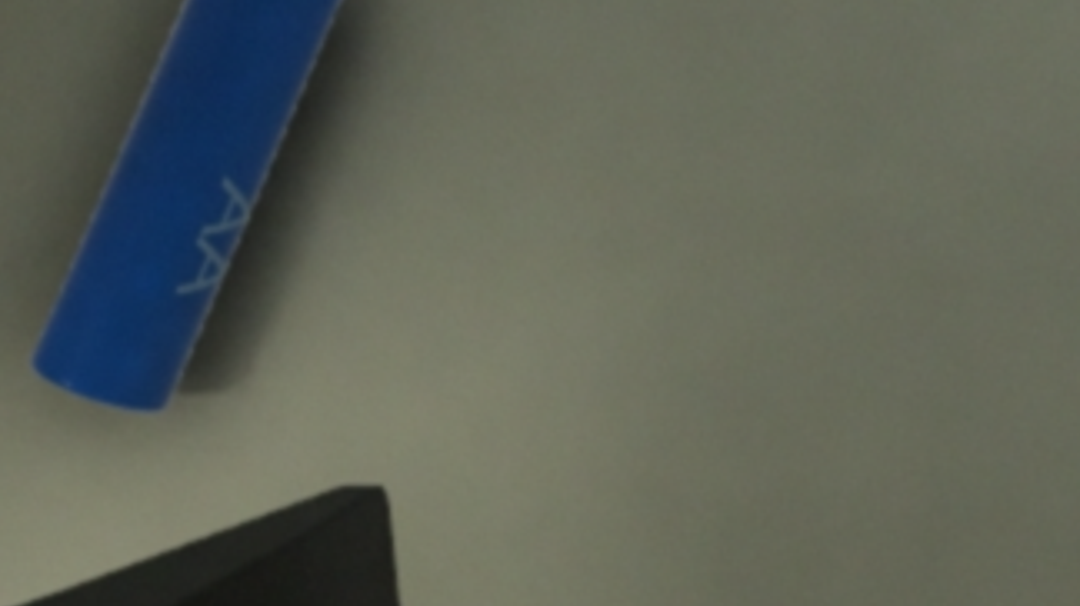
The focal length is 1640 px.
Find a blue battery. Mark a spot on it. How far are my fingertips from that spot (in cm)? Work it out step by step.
Where the fingertips would meet: pixel (770, 575), depth: about 10.3 cm
Blue battery: pixel (218, 121), depth: about 16.5 cm
Ahead = object depth - fingertip depth = 16.5 - 10.3 = 6.2 cm
Right of the fingertips: about -5.6 cm
Down from the fingertips: about -3.2 cm
Distance = sqrt(ahead^2 + right^2 + down^2) = sqrt(6.2^2 + (-5.6)^2 + (-3.2)^2) = 8.9 cm
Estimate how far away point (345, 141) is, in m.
0.178
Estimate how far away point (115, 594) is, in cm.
7.0
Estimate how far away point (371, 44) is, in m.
0.178
